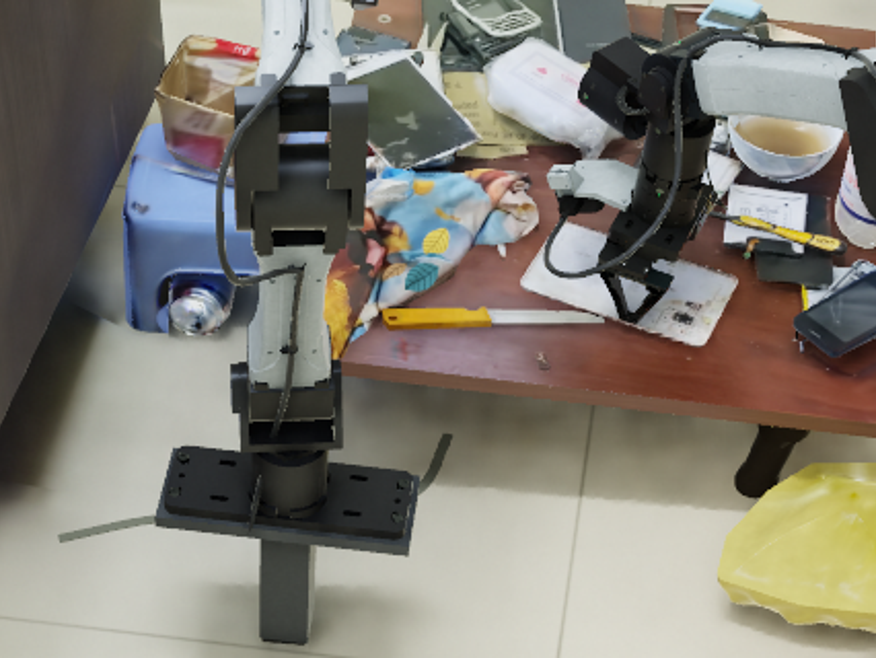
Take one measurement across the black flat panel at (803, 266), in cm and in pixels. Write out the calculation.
Physical size: about 7.0 cm
Edges: (757, 266), (832, 266)
Apparent size = 832 - 757 = 75 px
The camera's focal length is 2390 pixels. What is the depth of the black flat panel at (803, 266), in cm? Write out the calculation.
Distance = focal length * physical size / apparent size = 2390 * 7.0 / 75 = 223.1 cm
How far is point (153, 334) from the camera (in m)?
2.366
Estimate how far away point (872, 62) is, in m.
1.839
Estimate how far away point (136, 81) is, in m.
2.401
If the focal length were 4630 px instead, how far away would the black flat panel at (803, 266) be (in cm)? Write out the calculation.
Distance = focal length * physical size / apparent size = 4630 * 7.0 / 75 = 432.1 cm
